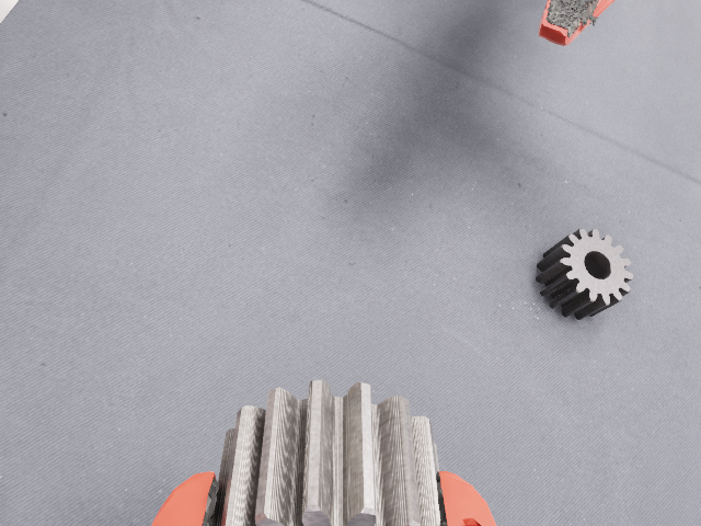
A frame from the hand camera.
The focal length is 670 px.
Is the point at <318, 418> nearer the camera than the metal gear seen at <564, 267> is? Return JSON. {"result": true}
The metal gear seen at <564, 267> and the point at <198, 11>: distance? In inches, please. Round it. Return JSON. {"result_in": 9}
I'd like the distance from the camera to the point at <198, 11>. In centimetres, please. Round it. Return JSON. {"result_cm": 37}
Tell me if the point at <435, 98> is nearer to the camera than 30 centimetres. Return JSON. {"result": false}
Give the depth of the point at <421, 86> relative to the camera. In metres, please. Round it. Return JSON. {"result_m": 0.39}
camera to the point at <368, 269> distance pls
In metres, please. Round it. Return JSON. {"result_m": 0.33}
